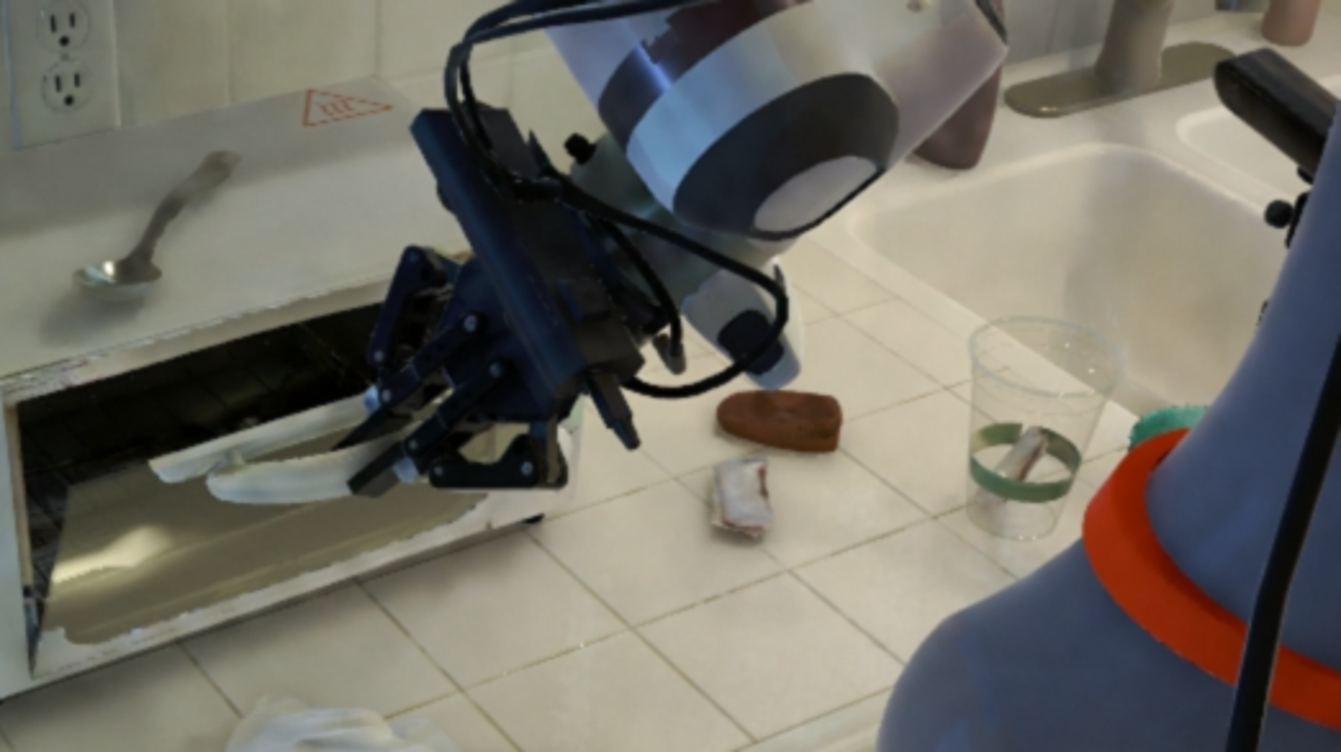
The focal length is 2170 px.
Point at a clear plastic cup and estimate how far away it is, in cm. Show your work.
Pixel: (1044, 363)
Opposite edges: (1041, 538), (1048, 318)
Span in the image = √((1048 - 1041)² + (538 - 318)²) = 220 px
Physical span ≈ 13.0 cm
Distance = focal length · physical span / span in the image = 2170 · 13.0 / 220 = 128.2 cm
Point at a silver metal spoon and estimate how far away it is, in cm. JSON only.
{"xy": [119, 275], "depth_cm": 107.5}
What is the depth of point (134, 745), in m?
1.103
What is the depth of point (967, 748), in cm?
54.5
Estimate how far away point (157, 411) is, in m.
1.284
